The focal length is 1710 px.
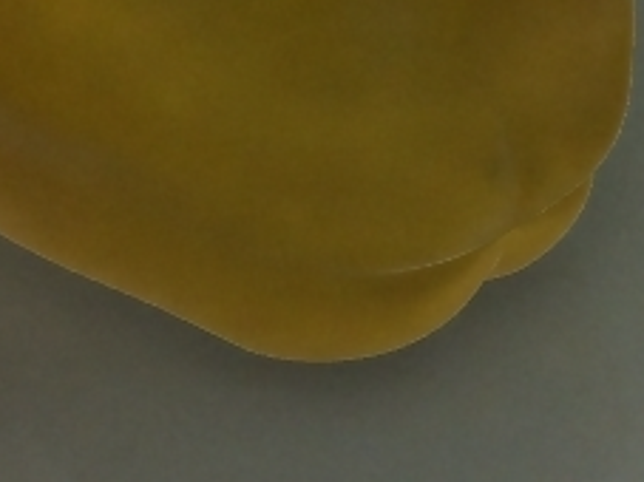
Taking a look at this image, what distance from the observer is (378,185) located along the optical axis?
0.545 feet

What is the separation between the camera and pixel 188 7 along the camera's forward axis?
0.550 ft

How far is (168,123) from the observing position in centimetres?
17.1

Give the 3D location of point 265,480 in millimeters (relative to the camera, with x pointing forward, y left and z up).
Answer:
(186, 6, -26)

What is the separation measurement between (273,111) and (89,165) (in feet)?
0.086

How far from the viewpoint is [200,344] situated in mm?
202

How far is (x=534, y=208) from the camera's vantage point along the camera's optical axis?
0.590 ft

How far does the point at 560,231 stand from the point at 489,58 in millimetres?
27

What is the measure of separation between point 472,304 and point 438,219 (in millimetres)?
34

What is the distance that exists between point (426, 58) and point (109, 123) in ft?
0.111

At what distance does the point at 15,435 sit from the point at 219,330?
0.089ft

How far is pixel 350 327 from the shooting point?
181 millimetres

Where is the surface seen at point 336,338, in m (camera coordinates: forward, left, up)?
(0.183, -0.001, -0.010)

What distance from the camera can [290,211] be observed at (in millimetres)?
169

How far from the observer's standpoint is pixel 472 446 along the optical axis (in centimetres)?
18.6

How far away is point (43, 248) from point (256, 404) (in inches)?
1.21

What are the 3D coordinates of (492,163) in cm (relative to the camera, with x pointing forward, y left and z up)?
(16.9, -1.7, 0.8)

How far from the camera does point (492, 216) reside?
0.174m
